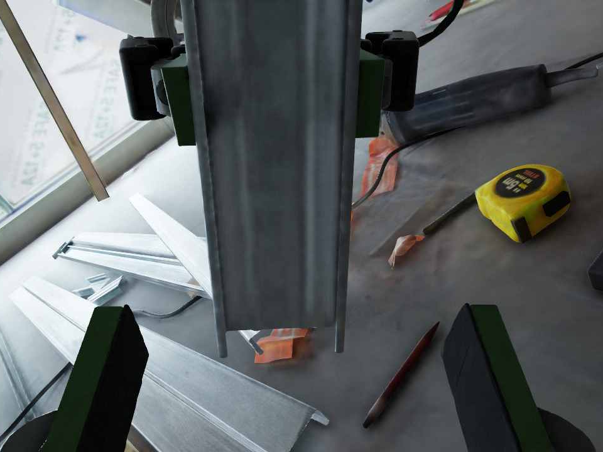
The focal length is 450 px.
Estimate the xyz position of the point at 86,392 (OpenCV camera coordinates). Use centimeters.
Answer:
(-4.8, 3.7, 9.9)

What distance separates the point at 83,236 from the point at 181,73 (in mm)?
1593

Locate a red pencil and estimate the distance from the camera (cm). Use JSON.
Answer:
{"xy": [416, 355], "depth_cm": 35.5}

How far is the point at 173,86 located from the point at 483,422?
0.390ft

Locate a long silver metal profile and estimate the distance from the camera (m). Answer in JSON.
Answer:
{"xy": [146, 265], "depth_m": 0.907}

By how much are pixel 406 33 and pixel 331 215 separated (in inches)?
3.85

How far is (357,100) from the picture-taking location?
0.443 feet

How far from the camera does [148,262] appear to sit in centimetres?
91.1

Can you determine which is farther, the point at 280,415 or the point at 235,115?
the point at 280,415

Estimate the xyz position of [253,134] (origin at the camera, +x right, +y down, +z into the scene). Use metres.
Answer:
(-0.016, -0.031, 0.151)

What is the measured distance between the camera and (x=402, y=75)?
17.6 cm

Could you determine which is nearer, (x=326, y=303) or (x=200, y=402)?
(x=326, y=303)

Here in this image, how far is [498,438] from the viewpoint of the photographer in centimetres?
9.9

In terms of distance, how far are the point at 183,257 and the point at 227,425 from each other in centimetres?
33.5

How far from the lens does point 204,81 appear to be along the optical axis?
14.2 centimetres

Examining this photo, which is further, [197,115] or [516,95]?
[516,95]

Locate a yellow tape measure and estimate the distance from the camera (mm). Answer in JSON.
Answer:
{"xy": [513, 193], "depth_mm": 406}

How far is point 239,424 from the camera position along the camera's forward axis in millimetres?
380

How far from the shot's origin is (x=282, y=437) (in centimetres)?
34.3

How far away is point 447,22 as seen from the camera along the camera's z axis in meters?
0.273

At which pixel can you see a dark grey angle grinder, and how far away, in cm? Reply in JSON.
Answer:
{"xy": [448, 114], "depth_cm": 62.3}
